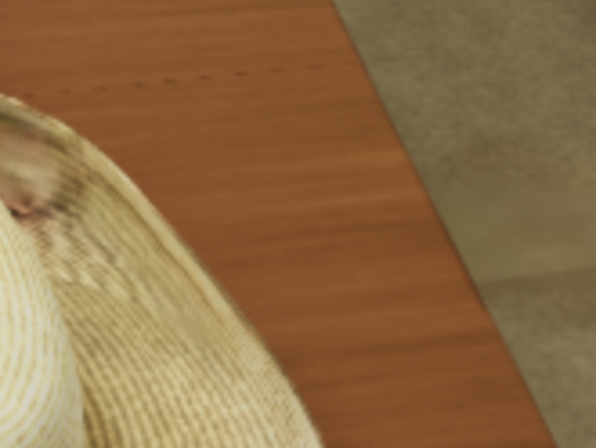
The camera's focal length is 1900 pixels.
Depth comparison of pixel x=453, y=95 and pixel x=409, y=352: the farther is pixel x=453, y=95.
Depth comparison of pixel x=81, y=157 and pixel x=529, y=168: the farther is pixel x=529, y=168.
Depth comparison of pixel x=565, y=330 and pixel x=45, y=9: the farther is pixel x=565, y=330.
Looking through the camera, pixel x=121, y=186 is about 65.6 cm away.
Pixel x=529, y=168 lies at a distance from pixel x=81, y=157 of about 136.6 cm.
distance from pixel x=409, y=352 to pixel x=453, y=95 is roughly 137.1 cm
